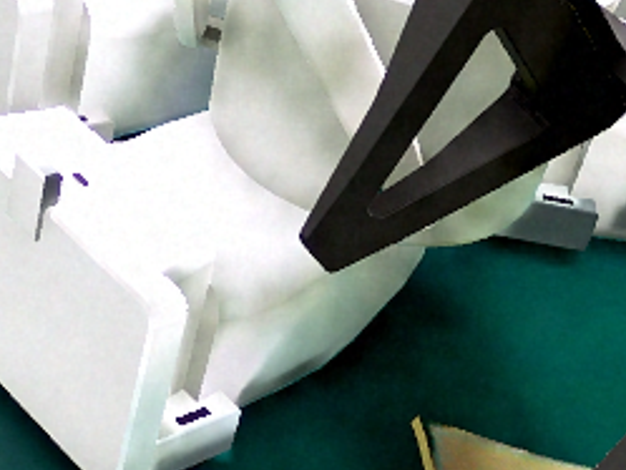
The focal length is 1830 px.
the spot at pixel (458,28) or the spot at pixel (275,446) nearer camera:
The spot at pixel (458,28)
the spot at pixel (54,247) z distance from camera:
42 centimetres
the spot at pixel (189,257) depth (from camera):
42 centimetres
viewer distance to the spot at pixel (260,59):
45 centimetres
